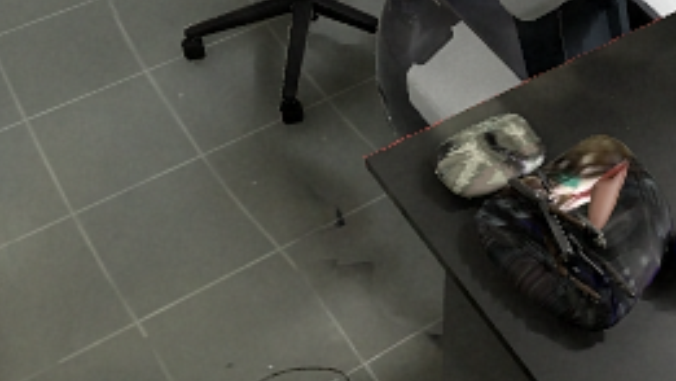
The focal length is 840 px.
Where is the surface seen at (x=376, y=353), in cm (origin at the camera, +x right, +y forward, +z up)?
(7.4, 151.3, -29.7)

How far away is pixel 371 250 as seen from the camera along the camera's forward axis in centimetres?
165.3

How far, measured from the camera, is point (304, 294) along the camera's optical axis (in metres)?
1.605

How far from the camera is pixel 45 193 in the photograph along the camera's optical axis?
1.815 m

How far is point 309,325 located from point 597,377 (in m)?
0.990

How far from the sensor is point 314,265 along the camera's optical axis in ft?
5.390

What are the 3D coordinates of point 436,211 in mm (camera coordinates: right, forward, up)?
(87, 719, -18)

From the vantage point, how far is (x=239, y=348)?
1548 millimetres

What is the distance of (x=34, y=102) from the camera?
1.980 meters

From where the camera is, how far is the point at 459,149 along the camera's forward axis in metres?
0.737

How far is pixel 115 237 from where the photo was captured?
1729 millimetres

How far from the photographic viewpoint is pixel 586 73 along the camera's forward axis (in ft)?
2.640

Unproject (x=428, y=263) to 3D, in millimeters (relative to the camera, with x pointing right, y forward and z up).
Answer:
(180, 1621, -142)
